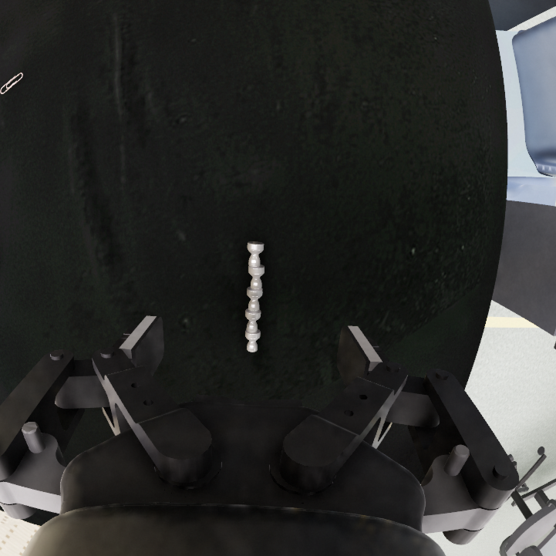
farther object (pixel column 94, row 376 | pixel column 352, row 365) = Pixel column 352, row 365
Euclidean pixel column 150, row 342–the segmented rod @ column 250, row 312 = 9.9 cm
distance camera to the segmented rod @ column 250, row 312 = 21.7 cm
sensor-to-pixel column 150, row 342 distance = 12.5 cm
